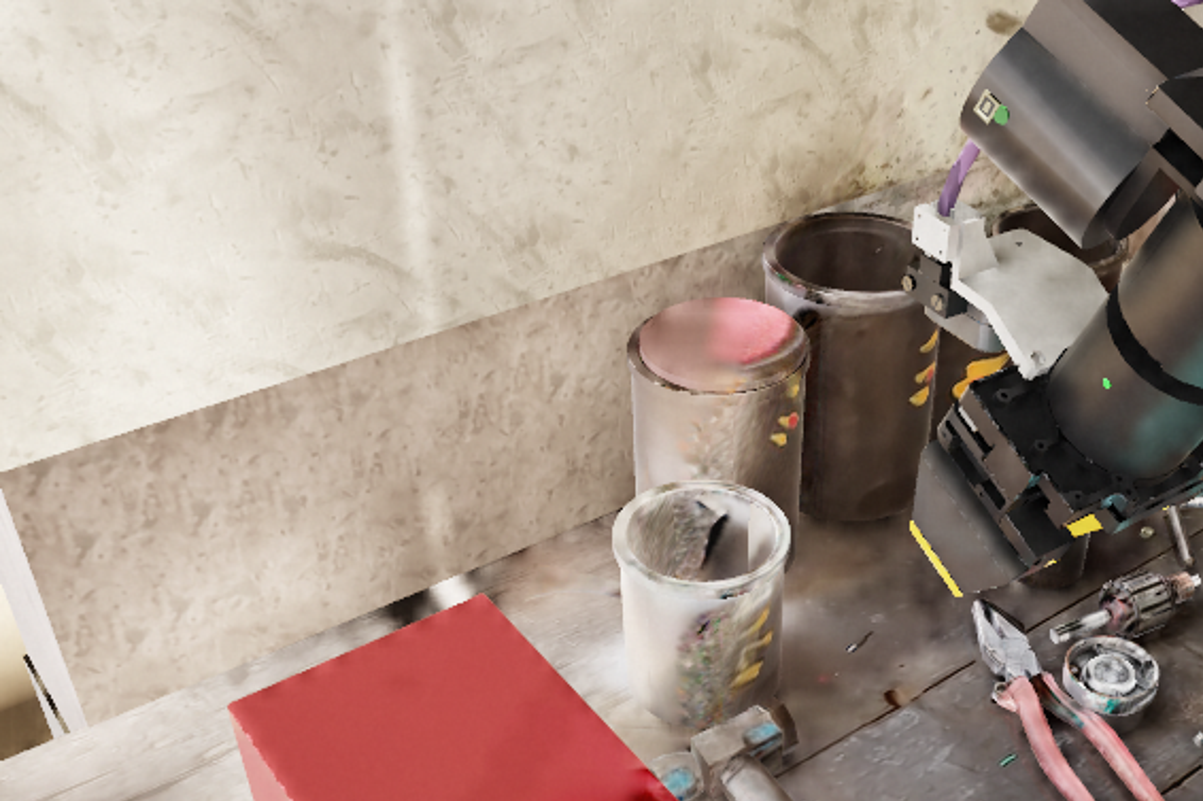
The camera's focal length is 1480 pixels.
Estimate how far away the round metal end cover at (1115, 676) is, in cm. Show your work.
True size ≈ 6.0 cm
Edges: (1062, 676), (1159, 676)
Apparent size = 1159 − 1062 = 97 px
Distance = focal length × true size ÷ apparent size = 1480 × 6.0 ÷ 97 = 91.5 cm
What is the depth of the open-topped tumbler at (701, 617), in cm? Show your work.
True size ≈ 15.0 cm
Edges: (701, 480), (701, 728)
Apparent size = 728 − 480 = 248 px
Distance = focal length × true size ÷ apparent size = 1480 × 15.0 ÷ 248 = 89.5 cm
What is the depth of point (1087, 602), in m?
1.004
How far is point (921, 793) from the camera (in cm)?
86.2
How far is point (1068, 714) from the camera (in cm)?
90.3
